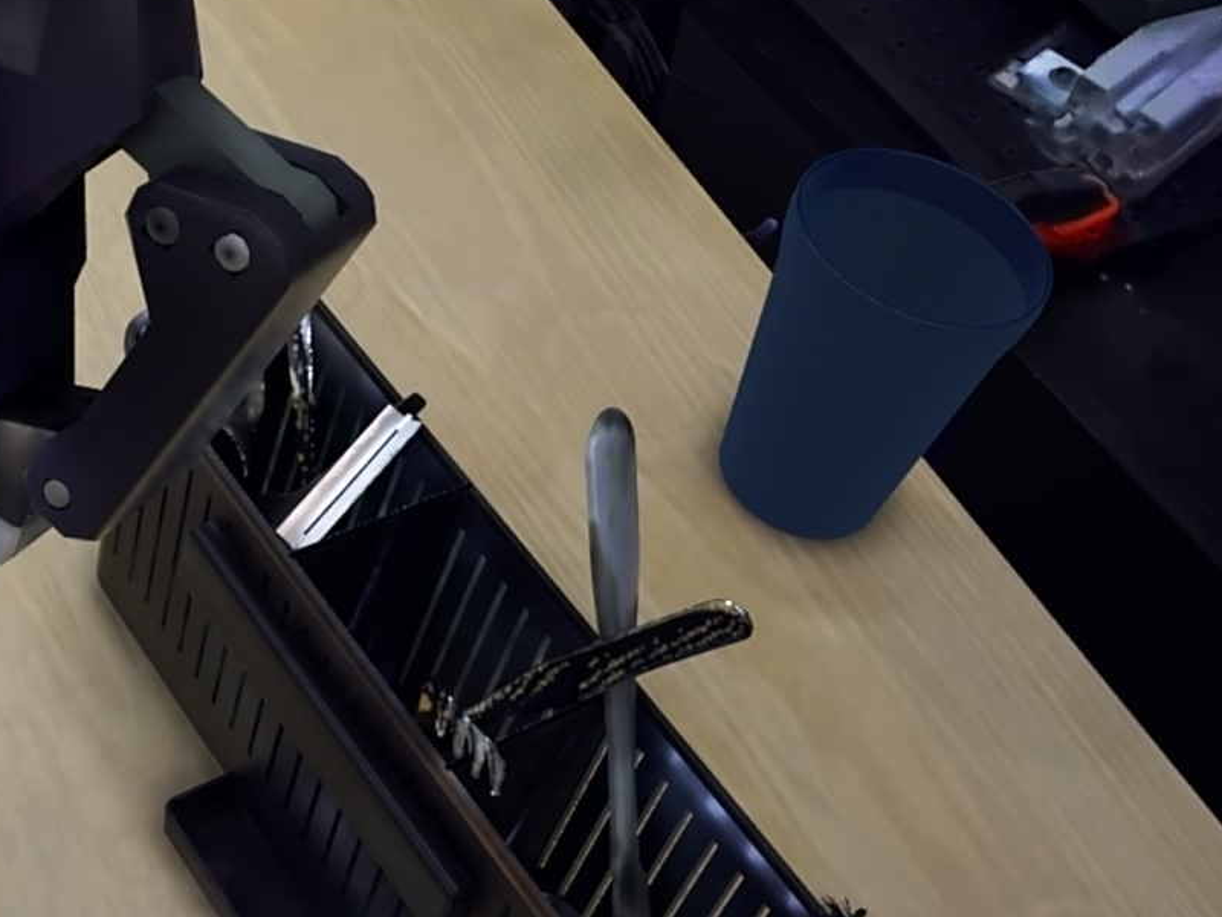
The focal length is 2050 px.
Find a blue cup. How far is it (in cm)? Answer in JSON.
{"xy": [888, 311], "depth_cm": 62.5}
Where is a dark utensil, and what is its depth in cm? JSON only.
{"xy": [454, 731], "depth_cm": 44.7}
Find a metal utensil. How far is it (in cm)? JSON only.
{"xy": [625, 911], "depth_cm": 51.9}
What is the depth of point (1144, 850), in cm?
65.2
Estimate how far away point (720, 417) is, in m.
0.754
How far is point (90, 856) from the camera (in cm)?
58.3
